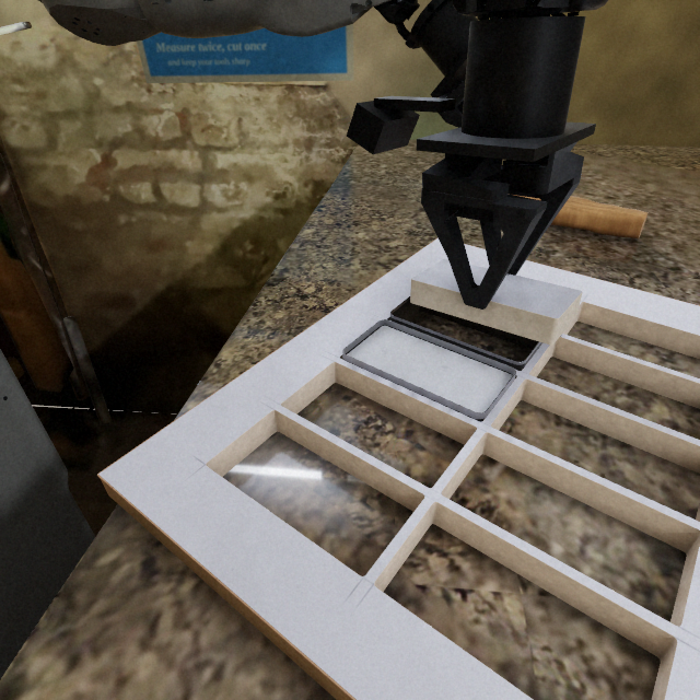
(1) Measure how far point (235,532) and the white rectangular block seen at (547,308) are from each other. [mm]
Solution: 217 mm
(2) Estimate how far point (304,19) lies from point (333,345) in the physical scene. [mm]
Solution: 414 mm
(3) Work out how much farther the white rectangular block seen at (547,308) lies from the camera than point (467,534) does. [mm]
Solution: 63 mm
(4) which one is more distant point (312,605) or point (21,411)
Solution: point (21,411)
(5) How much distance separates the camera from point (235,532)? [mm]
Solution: 231 mm
